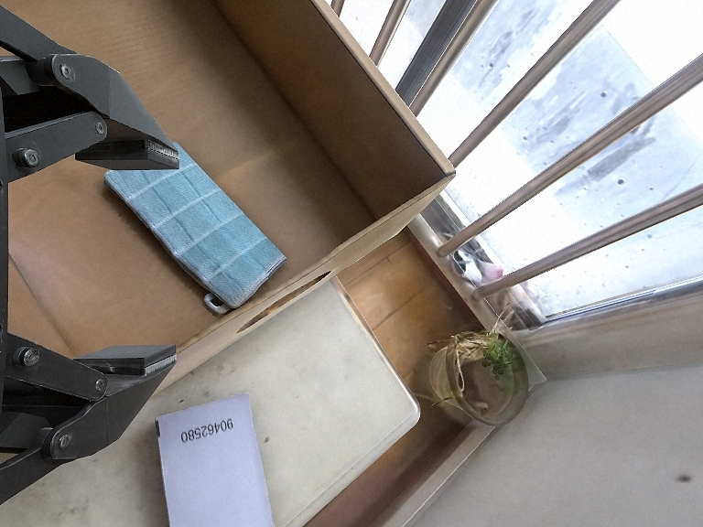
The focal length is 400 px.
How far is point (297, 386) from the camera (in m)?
0.304
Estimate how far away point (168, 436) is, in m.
0.240
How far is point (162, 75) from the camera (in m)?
0.348
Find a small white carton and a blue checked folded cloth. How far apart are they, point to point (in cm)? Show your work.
Small white carton: at (232, 474), depth ≈ 24.4 cm
Blue checked folded cloth: at (170, 198), depth ≈ 30.2 cm
Offset in the image plane ≈ 18.6 cm
Depth offset = 30.2 - 24.4 = 5.8 cm
Total distance = sqrt(offset in the image plane^2 + depth offset^2) = sqrt(18.6^2 + 5.8^2) = 19.5 cm
